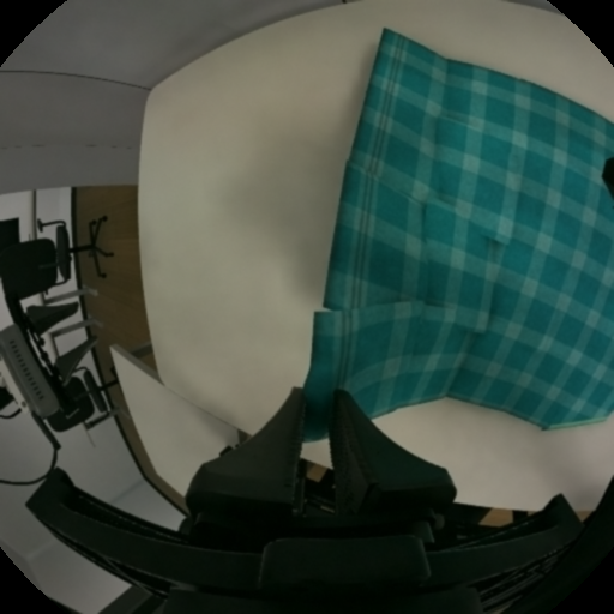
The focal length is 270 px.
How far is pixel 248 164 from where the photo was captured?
0.272m

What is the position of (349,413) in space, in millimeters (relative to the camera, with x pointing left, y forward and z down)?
(-15, 90, 38)

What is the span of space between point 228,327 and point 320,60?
34.7 centimetres

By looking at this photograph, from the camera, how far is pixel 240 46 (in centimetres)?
22.8

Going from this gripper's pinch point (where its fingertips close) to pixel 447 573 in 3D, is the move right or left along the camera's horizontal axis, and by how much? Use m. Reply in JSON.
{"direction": "right", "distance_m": 0.018}

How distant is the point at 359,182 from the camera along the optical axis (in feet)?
0.476

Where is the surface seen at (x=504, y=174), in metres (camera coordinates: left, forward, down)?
(-0.157, 0.155, -0.105)

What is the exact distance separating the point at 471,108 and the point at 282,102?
19.2 centimetres

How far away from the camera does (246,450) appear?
6.3 centimetres

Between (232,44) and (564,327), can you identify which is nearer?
(564,327)

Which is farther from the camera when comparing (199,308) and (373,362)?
(199,308)

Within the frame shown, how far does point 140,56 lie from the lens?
230mm

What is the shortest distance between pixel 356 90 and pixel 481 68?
123mm

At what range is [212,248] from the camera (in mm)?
328

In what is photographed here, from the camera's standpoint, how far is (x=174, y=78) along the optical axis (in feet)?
0.951

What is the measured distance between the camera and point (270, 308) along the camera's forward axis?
308mm

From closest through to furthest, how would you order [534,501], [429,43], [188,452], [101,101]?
[429,43]
[534,501]
[101,101]
[188,452]

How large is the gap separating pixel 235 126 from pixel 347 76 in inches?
5.71

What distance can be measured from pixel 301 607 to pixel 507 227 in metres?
0.238

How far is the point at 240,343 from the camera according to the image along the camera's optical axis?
347 mm

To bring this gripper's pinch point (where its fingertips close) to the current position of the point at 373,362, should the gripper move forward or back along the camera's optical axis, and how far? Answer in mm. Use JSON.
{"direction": "forward", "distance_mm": 28}

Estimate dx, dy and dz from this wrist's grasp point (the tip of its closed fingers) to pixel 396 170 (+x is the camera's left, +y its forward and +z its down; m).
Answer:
(-0.055, 0.041, -0.136)

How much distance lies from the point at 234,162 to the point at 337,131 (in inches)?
5.16

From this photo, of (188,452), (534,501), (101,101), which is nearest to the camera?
(534,501)

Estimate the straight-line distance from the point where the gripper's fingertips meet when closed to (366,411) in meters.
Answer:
0.058

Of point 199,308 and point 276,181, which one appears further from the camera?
point 199,308

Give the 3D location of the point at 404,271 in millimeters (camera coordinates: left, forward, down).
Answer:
(-60, 155, -22)
